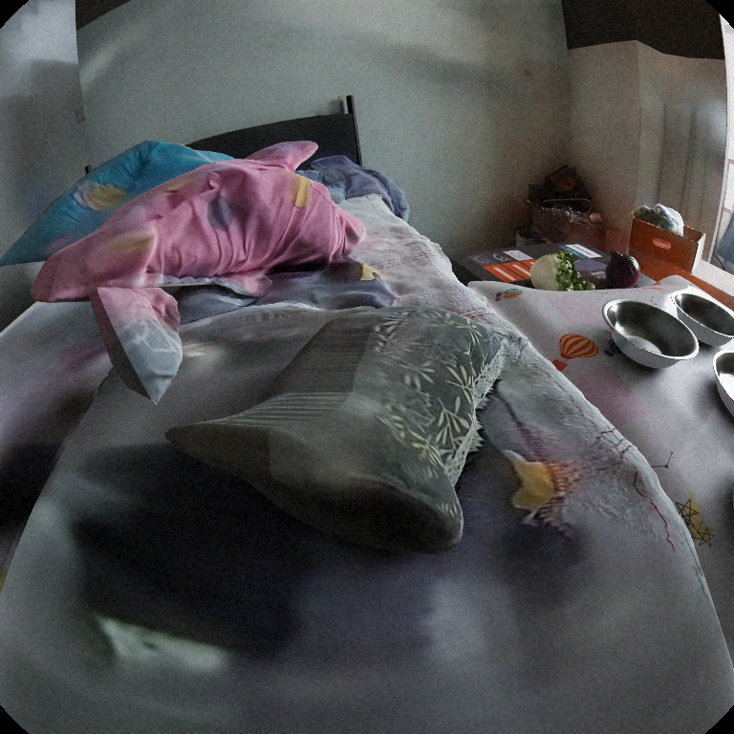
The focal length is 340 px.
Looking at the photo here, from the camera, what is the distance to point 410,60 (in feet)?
3.976

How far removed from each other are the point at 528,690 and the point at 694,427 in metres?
0.354

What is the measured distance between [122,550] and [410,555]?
216 millimetres

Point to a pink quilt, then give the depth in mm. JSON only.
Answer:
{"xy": [154, 237], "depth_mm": 324}

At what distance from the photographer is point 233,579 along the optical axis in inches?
7.15

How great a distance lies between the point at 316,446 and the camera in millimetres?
152

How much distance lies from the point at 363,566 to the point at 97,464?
0.933 feet

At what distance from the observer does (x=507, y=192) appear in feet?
5.450

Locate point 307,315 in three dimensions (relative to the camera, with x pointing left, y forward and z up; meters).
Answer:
(0.071, 0.403, 0.061)

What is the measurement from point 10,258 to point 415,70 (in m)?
1.786

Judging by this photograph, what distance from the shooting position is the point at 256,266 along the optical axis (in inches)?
20.71

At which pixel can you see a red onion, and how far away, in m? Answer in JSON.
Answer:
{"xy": [616, 275], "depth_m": 0.627}

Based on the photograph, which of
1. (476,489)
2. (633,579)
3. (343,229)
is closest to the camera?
(633,579)

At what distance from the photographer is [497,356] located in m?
0.310

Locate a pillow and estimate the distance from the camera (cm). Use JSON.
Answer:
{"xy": [316, 444], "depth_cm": 15.2}

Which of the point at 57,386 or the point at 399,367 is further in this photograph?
the point at 57,386

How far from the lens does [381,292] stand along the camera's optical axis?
48.1 cm

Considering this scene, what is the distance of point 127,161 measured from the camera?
55.9 centimetres

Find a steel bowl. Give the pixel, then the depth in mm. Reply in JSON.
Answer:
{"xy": [650, 339], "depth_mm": 405}

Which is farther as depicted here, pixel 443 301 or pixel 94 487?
pixel 443 301

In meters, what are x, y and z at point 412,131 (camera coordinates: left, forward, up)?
(-0.230, 1.449, 1.192)
